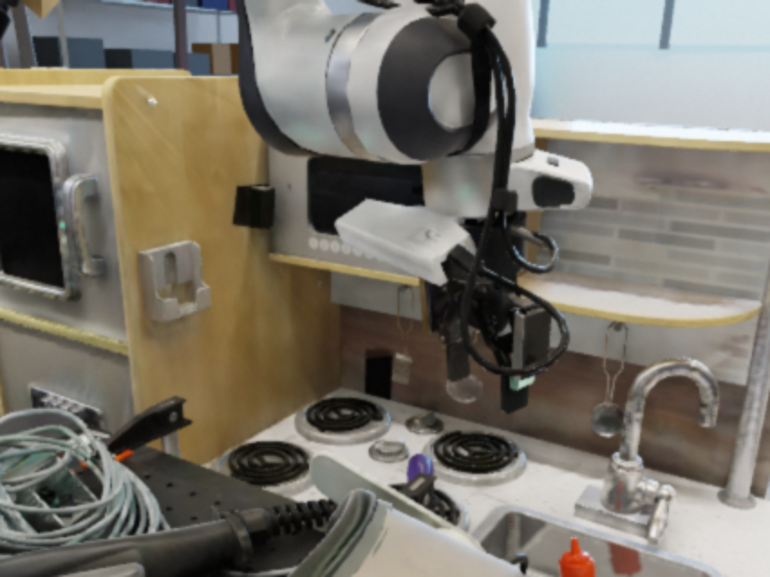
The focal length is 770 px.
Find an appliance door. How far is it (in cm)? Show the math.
Pixel: (44, 194)
Endpoints: (29, 103), (52, 321)
Size in the image = √((52 − 29)² + (321 − 103)²) = 219 px
True size ≈ 24.2 cm
Distance from the camera = focal length × true size / size in the image = 770 × 24.2 / 219 = 85.1 cm
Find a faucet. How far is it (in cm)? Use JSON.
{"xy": [633, 415], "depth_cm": 81.9}
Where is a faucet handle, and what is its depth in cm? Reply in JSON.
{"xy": [660, 520], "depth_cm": 80.3}
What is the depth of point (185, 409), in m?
0.911
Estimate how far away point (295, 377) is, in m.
1.092
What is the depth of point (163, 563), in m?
0.480
